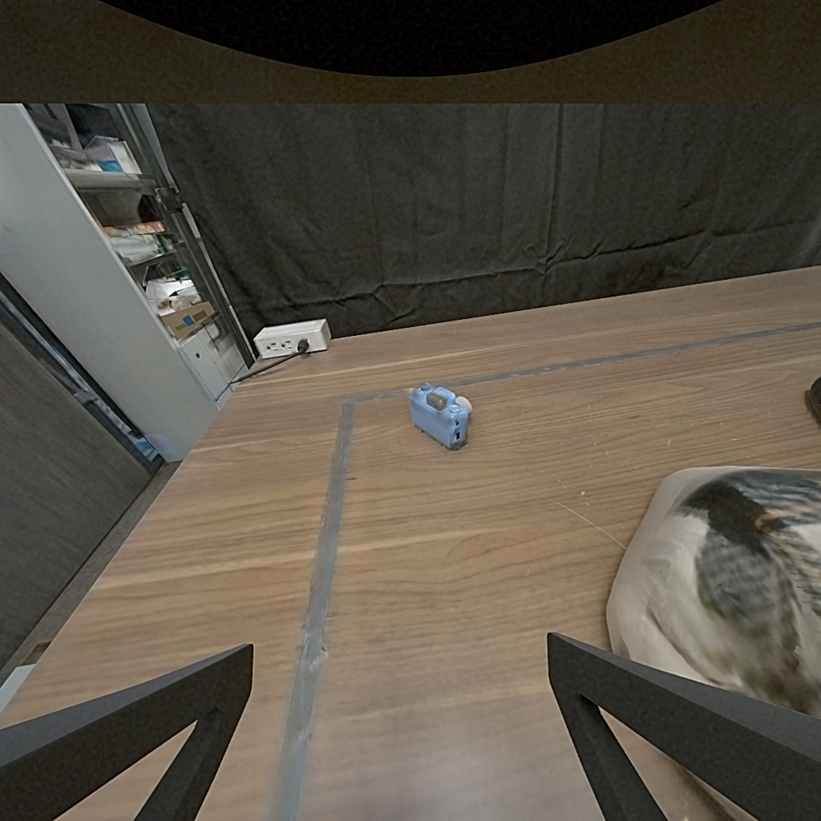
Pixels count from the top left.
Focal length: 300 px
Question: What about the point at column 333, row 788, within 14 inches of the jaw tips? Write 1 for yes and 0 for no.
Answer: 1

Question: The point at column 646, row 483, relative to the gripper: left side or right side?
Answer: With respect to the fingers, the point at column 646, row 483 is located on the right.

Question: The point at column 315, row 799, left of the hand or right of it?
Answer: The point at column 315, row 799 lies to the gripper's left.

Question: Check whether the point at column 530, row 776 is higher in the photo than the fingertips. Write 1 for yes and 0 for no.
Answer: 0.

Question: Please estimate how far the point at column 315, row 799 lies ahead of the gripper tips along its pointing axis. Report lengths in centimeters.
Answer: Only counting the approach direction, the point at column 315, row 799 is forward of the fingertip plane by 8.1 centimeters.

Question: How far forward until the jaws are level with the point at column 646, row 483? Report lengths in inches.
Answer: The axial distance from the jaws to the point at column 646, row 483 is 7.7 inches.

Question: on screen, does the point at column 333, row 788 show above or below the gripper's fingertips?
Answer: The point at column 333, row 788 appears below the gripper's fingertips in the photo.

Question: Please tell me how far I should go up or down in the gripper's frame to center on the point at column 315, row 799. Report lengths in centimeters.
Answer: The TCP, moving up or down in the end effector's frame to center on the point at column 315, row 799, needs to go 12.6 centimeters down.

